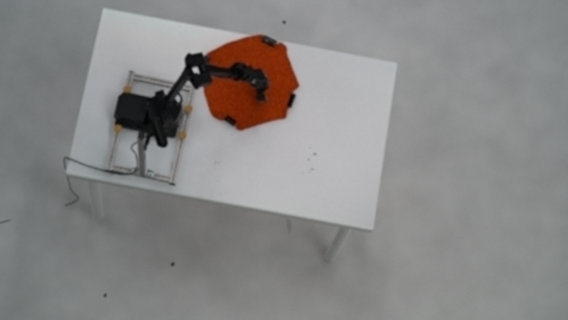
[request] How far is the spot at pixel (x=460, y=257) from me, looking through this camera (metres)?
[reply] 5.11 m
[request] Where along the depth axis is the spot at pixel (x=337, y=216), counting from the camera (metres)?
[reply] 4.35 m
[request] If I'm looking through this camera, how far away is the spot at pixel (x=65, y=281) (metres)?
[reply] 4.95 m
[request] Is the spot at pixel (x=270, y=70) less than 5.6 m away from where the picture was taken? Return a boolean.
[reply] true
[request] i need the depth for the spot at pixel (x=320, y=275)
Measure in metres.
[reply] 5.05 m
